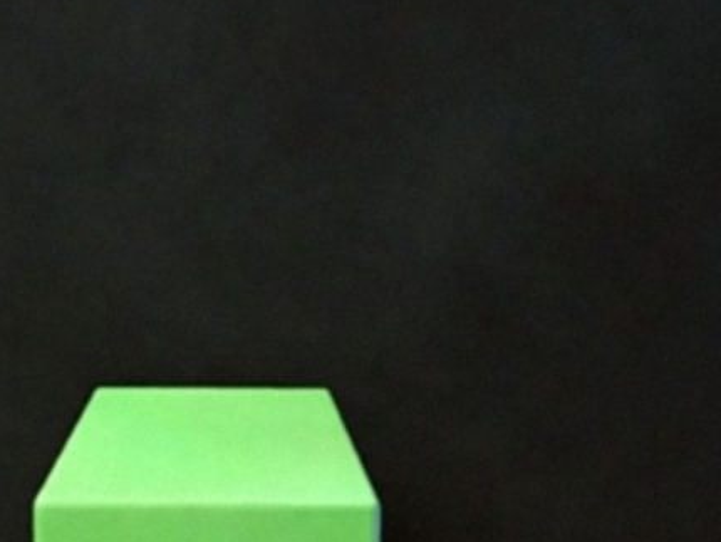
lens-to-point at 332,259 distance: 217mm
the point at 381,150 depth (from camera): 216mm
the green block at 225,515 distance from viewpoint: 123mm
the point at 121,175 z distance from camera: 215mm
the point at 250,57 camera distance: 215mm
camera depth of the point at 507,123: 217mm
lens-to-point at 368,135 distance: 216mm
point-to-point distance the point at 250,57–the green block at 225,515: 105mm
